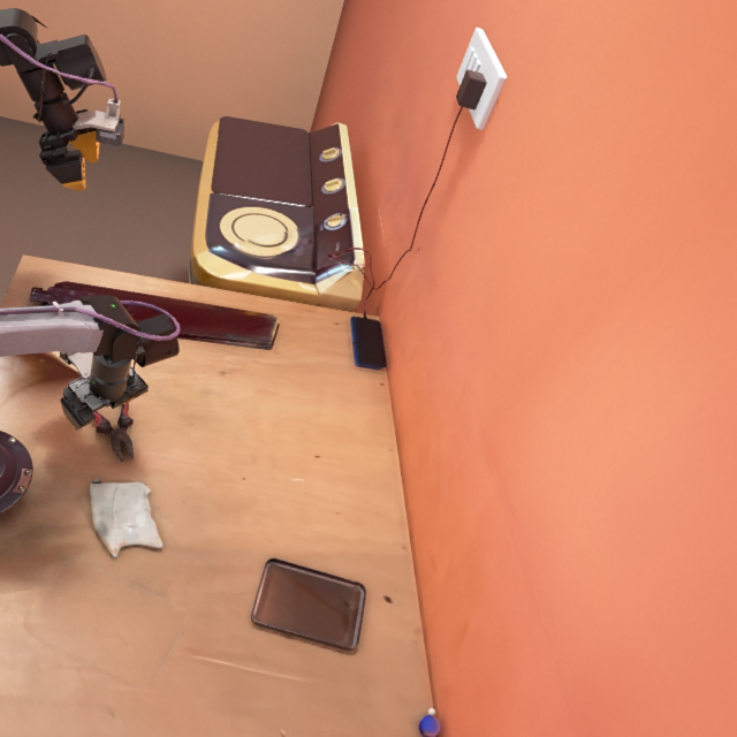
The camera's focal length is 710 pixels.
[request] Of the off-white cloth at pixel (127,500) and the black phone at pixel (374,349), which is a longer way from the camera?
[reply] black phone
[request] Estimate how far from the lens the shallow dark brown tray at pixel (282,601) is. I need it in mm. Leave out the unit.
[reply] 1145
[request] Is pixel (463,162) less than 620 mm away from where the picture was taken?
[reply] No
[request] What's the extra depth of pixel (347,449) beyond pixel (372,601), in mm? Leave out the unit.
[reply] 216
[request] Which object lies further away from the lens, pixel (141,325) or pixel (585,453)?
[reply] pixel (141,325)
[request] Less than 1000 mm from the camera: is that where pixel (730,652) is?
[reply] Yes
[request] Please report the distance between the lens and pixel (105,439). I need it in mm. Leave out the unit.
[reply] 1261
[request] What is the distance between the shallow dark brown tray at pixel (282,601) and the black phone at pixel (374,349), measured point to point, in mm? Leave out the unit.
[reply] 659
